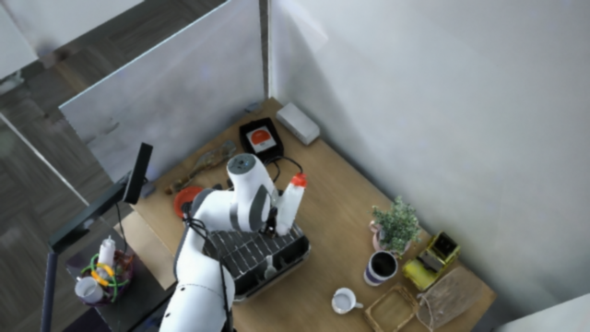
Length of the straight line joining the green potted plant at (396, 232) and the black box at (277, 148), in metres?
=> Approx. 0.58 m.
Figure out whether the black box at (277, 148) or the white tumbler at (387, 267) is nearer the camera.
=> The white tumbler.
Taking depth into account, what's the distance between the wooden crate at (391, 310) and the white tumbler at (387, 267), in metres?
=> Approx. 0.15 m.
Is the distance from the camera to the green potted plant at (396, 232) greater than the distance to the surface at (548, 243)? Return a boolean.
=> True
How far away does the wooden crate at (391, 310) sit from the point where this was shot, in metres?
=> Approx. 1.45 m.
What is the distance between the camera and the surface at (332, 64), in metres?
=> Approx. 1.44 m.
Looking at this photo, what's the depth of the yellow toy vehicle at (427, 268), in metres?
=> Approx. 1.45 m.
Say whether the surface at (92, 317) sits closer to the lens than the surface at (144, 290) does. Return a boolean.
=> False
